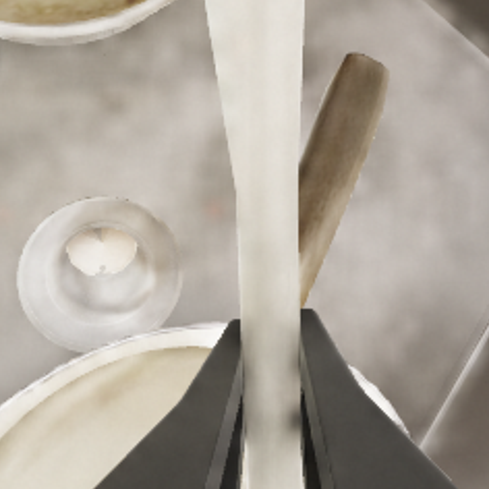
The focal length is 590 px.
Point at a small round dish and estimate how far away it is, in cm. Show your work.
Position in the image: (71, 303)
Endpoints: (18, 297), (177, 244)
Apparent size = sqrt((177 - 18)^2 + (297 - 244)^2) = 168 px
True size: about 9.6 cm
Distance from the camera = focal length * true size / apparent size = 590 * 9.6 / 168 = 33.7 cm
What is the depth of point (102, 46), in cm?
33.7
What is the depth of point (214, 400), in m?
0.091
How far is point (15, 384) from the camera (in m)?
0.340
